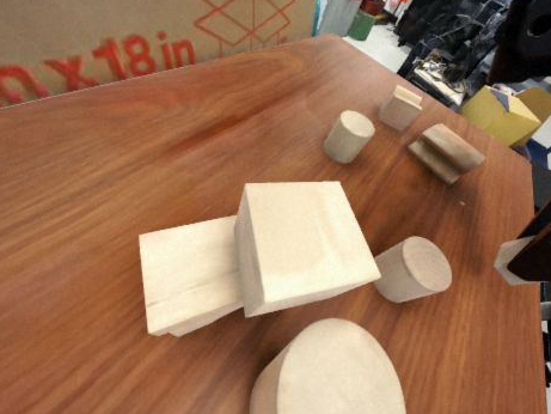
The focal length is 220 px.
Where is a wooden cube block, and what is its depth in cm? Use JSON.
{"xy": [316, 257], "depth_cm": 5.2}
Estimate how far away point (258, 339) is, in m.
0.102
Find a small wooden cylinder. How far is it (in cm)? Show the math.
Position in the image: (409, 267)
Endpoints: (402, 241), (417, 297)
Span in pixels = √((417 − 402)² + (297 − 241)²) = 58 px
Actual span ≈ 2.9 cm
Depth = focal length × actual span ÷ span in pixels = 220 × 2.9 ÷ 58 = 11.0 cm
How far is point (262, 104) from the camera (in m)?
0.200
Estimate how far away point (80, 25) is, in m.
0.152
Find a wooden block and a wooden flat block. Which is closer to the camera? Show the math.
Wooden block: pixel (450, 153), depth ≈ 19.8 cm
Wooden flat block: pixel (184, 263), depth ≈ 7.0 cm
Depths: 7.0 < 19.8
Closer to the camera: wooden flat block
